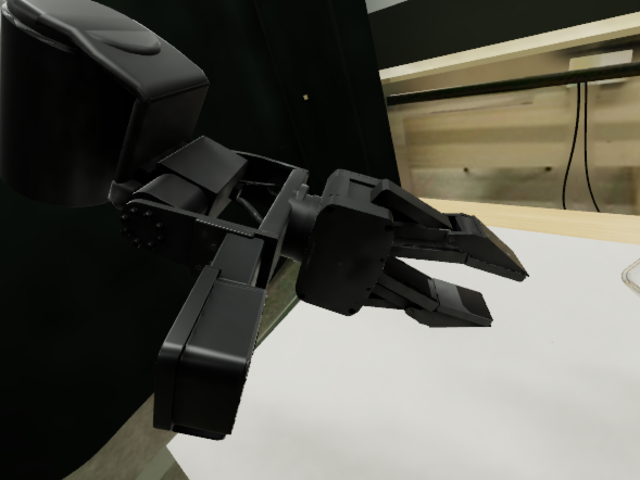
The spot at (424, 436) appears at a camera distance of 33 centimeters.
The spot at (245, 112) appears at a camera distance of 147 centimeters.
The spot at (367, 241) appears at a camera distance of 19 centimeters.
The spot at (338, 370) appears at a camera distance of 40 centimeters.
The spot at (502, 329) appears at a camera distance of 39 centimeters.
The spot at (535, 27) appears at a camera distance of 112 centimeters.
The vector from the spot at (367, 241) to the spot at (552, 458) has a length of 25 centimeters.
